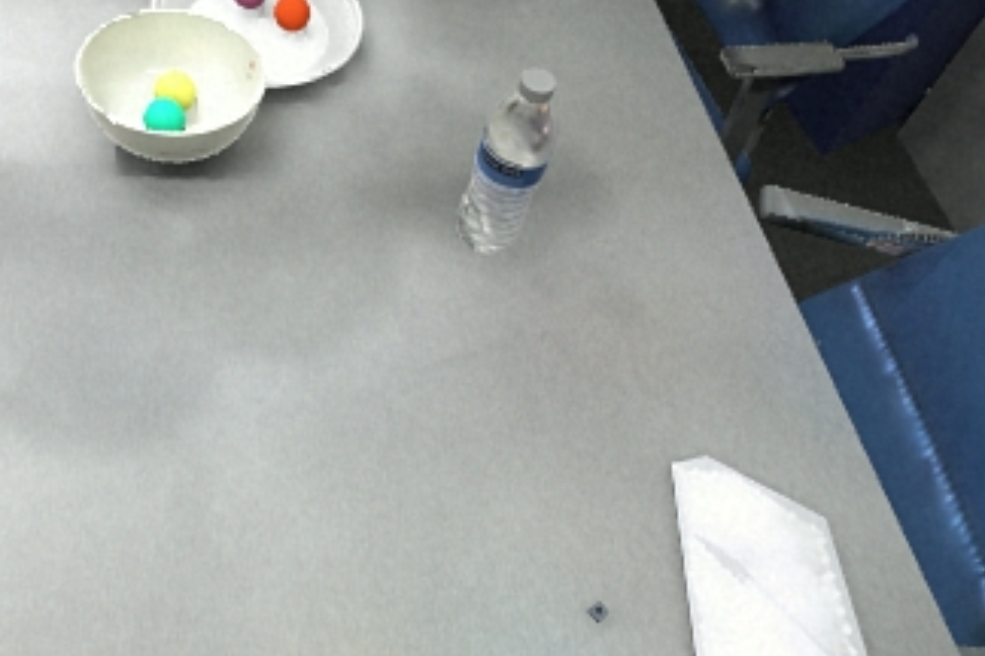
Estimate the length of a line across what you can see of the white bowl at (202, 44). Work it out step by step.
Physical size ~ 17.5 cm
Edge pixels: (79, 85), (266, 85)
Size in pixels = 266 - 79 = 187 px
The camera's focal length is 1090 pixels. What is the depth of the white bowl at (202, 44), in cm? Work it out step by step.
Depth = focal length * physical size / size in pixels = 1090 * 17.5 / 187 = 102.0 cm
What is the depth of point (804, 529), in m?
0.911
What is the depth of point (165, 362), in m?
0.924
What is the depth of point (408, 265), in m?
1.018
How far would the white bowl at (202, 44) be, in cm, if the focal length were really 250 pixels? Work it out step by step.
Depth = focal length * physical size / size in pixels = 250 * 17.5 / 187 = 23.4 cm
